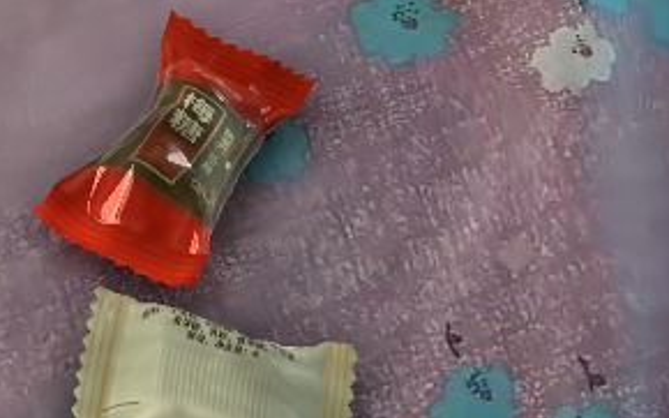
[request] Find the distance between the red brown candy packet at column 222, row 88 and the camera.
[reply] 26.4 centimetres.
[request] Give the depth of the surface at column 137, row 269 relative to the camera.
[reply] 24.9 centimetres.
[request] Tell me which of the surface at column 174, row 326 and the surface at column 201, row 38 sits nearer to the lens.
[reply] The surface at column 174, row 326.
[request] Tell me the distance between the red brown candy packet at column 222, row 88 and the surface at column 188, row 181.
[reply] 2.5 centimetres.
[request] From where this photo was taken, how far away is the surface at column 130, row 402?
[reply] 23.4 centimetres.
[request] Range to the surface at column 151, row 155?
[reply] 25.0 centimetres.
